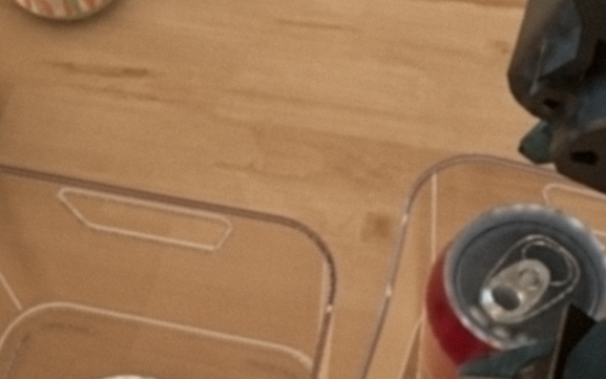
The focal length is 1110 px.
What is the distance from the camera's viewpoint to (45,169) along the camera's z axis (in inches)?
21.29

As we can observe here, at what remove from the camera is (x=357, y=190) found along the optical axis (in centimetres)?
52.5

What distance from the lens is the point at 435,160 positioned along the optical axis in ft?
1.743

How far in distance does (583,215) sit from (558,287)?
16.3cm

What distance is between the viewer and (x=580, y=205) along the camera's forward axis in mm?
513

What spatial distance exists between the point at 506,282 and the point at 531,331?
0.059 ft

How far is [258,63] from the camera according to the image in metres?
0.568

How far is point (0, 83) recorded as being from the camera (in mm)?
570

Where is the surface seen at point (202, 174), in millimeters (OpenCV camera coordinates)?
(-48, -7, 534)

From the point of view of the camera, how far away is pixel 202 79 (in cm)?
56.5

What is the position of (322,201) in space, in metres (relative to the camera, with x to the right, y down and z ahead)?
(0.009, 0.006, 0.522)

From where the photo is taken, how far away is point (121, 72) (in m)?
0.570

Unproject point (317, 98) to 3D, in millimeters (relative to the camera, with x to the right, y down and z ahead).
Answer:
(7, -45, 554)

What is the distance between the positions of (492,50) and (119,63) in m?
0.190

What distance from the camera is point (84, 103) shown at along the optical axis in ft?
1.839
